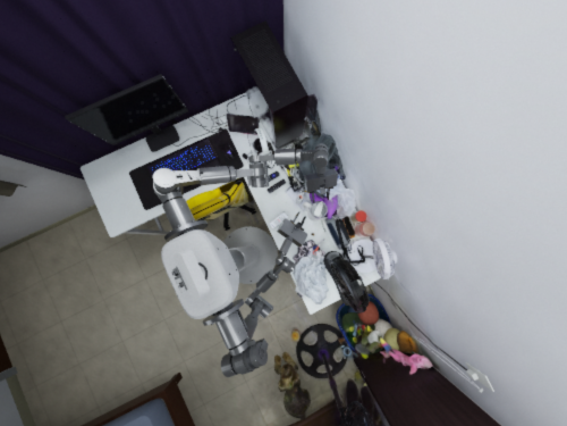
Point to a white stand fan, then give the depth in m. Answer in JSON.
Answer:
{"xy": [373, 249], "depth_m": 1.323}

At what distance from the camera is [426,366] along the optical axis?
5.046 ft

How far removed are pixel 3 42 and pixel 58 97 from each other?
31.0 centimetres

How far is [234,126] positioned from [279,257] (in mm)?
987

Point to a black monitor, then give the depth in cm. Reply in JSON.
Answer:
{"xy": [103, 115], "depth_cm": 131.4}

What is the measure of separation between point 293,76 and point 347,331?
210.1 centimetres

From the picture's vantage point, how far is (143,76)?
132.0cm

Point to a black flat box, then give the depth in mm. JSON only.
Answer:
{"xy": [250, 124], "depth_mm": 1624}

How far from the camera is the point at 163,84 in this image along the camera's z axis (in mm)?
1301

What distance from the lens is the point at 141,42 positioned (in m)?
1.156

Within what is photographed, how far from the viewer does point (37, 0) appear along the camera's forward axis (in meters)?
0.885

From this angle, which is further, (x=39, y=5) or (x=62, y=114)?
(x=62, y=114)

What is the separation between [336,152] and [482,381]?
138.3 cm

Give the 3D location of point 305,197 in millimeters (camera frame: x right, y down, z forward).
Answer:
(166, -98, 1606)

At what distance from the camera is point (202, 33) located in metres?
1.241

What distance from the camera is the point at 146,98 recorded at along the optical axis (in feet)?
4.377

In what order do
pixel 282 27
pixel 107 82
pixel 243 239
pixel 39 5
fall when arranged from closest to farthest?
1. pixel 39 5
2. pixel 107 82
3. pixel 282 27
4. pixel 243 239

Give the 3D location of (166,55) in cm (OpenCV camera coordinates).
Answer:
(-59.4, -80.1, 126.0)

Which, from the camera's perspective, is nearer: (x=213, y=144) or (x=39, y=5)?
(x=39, y=5)

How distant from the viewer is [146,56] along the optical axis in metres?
1.233
